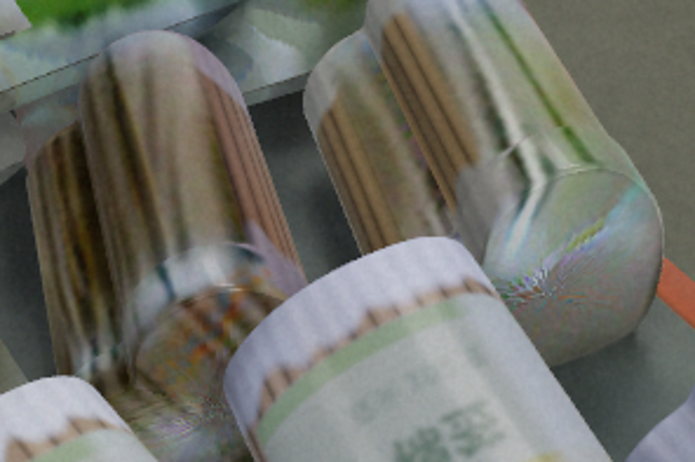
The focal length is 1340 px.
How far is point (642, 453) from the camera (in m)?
0.211
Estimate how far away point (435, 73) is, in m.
0.248
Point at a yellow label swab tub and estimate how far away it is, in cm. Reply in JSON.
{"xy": [459, 444], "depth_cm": 19.2}
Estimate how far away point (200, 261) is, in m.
0.218
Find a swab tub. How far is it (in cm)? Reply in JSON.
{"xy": [393, 109], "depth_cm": 26.2}
